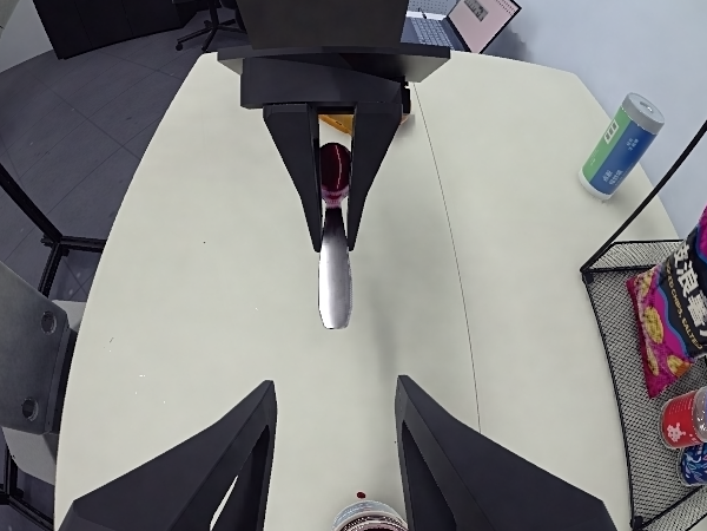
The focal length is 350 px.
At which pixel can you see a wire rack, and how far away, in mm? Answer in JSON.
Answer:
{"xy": [638, 520], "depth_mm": 206}

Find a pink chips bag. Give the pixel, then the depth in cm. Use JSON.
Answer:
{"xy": [694, 314], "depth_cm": 20.2}

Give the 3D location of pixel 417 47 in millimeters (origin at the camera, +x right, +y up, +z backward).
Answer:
(28, 93, -130)

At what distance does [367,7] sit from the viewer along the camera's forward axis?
7.1 centimetres

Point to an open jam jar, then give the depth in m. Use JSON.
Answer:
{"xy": [369, 530], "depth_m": 0.211}

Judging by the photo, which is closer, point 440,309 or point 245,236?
point 440,309

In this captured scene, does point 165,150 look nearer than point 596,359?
No

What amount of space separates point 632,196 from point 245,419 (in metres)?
0.591

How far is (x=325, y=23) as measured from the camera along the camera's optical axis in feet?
0.252

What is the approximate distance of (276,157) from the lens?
42.3 cm

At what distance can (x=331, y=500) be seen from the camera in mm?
242

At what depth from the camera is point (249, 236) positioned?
1.191ft

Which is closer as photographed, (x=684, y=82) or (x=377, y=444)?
(x=377, y=444)

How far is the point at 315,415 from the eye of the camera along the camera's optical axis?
277 millimetres

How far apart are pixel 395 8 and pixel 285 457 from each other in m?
0.296

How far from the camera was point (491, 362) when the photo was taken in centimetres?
30.3

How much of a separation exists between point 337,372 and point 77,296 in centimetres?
136.6

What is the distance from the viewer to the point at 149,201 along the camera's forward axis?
1.265 feet

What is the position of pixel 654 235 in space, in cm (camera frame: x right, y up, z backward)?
(44.3, 4.1, -38.8)

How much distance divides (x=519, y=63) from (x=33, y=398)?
100.0 centimetres
